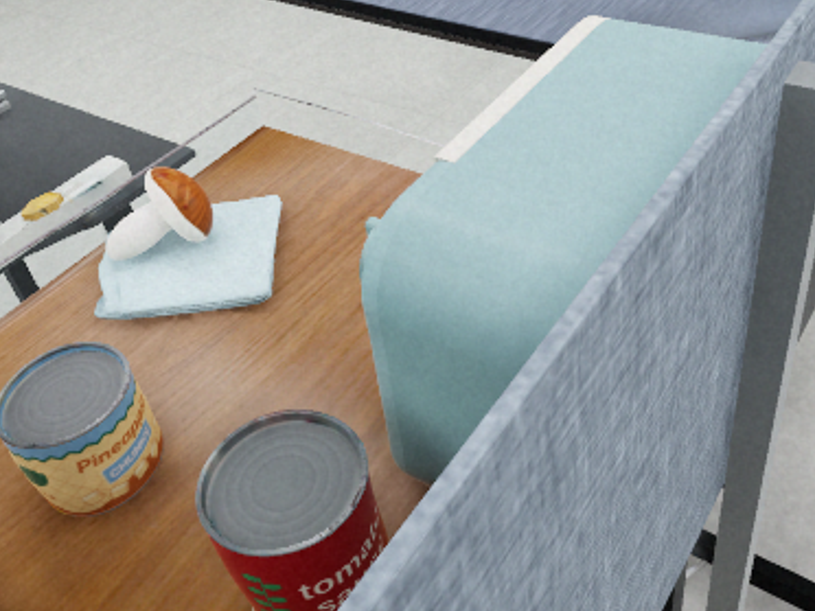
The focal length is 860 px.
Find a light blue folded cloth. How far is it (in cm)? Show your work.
Position in the image: (156, 279)
Edge pixels: (98, 274), (273, 248)
Span in pixels = √((273 - 98)² + (274 - 248)²) = 177 px
True span ≈ 11.9 cm
Depth = focal length × true span / span in pixels = 860 × 11.9 / 177 = 57.8 cm
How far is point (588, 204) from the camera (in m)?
0.32
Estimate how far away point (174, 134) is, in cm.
213.3
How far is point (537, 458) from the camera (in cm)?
23.0
